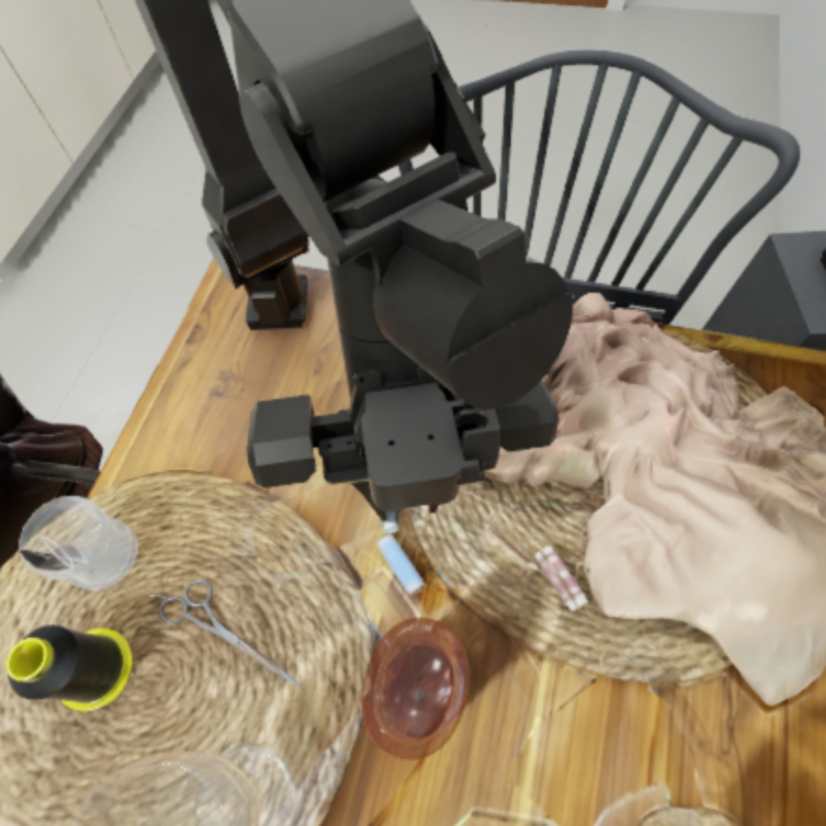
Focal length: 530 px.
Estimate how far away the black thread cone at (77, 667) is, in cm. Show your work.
Physical span ≈ 9.3 cm
Edges: (6, 662), (130, 672)
Span in pixels = √((130 − 6)² + (672 − 662)²) = 124 px
Depth = focal length × physical span / span in pixels = 530 × 9.3 / 124 = 39.8 cm
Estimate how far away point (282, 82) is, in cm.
18.5
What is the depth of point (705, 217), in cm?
160.3
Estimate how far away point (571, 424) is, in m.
0.451
